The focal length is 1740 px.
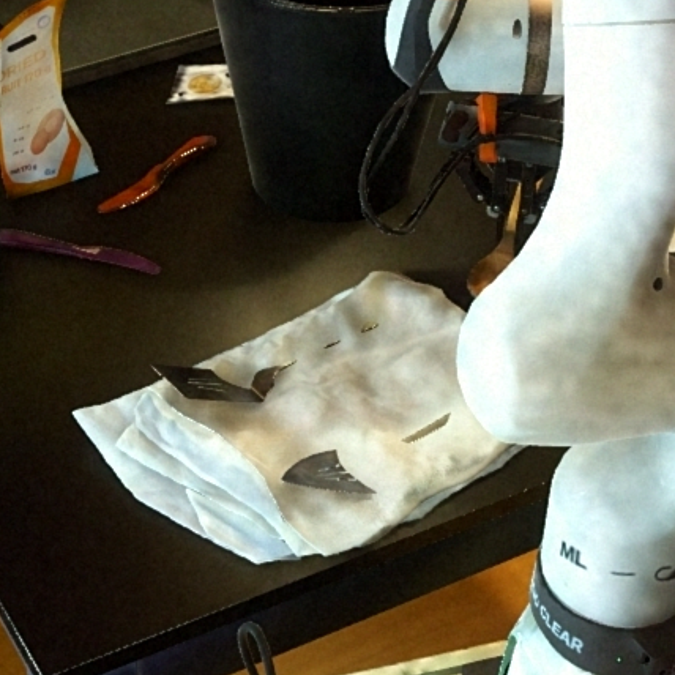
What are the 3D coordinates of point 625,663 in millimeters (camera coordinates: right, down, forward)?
(189, 214, 1136)

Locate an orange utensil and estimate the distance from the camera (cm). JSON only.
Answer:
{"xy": [188, 153], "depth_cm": 186.7}

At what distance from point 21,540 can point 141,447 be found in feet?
0.428

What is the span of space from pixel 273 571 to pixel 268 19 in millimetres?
523

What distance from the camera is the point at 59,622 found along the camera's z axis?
1.360m

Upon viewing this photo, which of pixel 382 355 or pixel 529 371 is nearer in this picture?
pixel 529 371

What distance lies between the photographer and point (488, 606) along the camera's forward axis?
2.398m

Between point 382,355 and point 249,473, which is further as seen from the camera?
point 382,355

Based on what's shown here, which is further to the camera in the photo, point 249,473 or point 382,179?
point 382,179

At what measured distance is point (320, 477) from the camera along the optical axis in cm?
144.3

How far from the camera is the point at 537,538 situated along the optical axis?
62.21 inches

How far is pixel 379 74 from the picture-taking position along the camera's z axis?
1.649 metres

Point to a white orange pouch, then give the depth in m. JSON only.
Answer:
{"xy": [18, 126], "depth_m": 1.762}

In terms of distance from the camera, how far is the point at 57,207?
5.899 feet

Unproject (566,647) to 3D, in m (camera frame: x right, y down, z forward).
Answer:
(0.152, 0.206, 1.150)

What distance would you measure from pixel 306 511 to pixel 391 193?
1.534ft

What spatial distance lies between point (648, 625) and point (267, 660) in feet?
0.900

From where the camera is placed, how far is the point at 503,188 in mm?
1659

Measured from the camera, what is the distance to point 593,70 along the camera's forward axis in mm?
991
